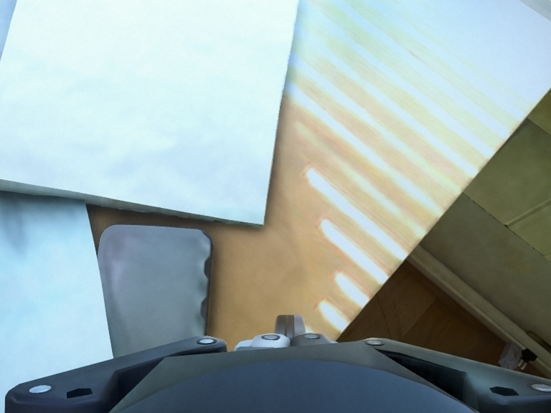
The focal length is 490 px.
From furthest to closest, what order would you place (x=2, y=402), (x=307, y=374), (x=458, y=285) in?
(x=458, y=285) → (x=2, y=402) → (x=307, y=374)

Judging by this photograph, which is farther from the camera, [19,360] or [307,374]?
[19,360]

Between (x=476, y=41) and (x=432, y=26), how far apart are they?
0.03 meters

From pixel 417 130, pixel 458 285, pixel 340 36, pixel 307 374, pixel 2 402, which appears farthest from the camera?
pixel 458 285

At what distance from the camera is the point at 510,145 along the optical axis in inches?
20.63

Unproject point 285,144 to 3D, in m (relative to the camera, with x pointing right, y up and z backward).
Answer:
(0.006, 0.038, -0.300)

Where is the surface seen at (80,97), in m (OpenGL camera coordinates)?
(-0.111, 0.062, -0.285)

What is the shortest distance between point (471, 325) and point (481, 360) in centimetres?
6.8

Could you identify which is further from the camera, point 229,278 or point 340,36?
point 340,36

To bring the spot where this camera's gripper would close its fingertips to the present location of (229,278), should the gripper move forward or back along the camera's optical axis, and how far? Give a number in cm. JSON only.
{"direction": "forward", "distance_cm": 8.5}

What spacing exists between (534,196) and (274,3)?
16.17 inches

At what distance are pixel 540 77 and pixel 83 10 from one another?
28.5 centimetres

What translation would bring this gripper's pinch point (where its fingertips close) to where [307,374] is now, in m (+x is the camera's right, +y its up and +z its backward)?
(-0.003, 0.037, 0.146)

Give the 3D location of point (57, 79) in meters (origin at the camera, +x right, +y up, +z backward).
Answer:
(-0.126, 0.073, -0.286)

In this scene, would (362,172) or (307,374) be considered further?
(362,172)

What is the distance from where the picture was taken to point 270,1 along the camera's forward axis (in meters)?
0.31

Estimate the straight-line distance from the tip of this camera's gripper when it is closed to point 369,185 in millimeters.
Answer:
128

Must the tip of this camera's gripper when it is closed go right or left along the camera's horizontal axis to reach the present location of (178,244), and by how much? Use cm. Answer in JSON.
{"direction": "left", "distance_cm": 6.0}

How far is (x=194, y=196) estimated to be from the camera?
28.2cm

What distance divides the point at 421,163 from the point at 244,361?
254 millimetres

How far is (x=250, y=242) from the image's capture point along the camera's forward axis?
0.930ft

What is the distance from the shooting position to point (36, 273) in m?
0.28

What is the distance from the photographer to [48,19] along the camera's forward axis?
0.30m

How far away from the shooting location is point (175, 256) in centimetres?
27.3

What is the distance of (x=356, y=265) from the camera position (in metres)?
0.28

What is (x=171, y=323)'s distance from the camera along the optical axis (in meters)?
0.26

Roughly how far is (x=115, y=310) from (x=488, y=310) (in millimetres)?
833
